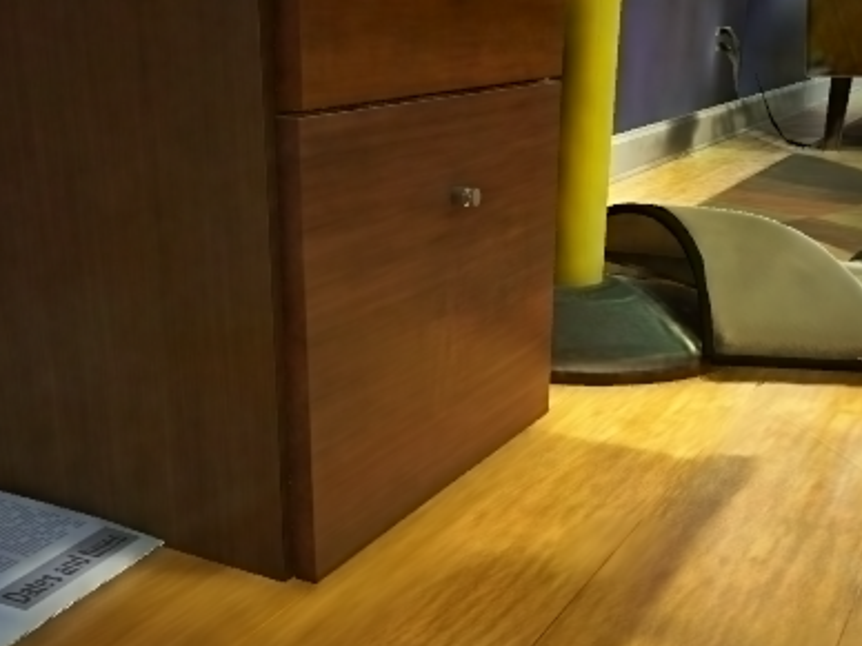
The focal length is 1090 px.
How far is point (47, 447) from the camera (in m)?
0.729
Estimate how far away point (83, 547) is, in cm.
68.1
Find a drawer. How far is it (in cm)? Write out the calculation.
Pixel: (432, 314)
Endpoints: (417, 98), (434, 496)
Apparent size = sqrt((434 - 417)^2 + (496 - 98)^2) = 398 px
Actual size ≈ 26.7 cm
Distance from the camera = focal length * actual size / apparent size = 1090 * 26.7 / 398 = 73.1 cm
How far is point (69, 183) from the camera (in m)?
0.642
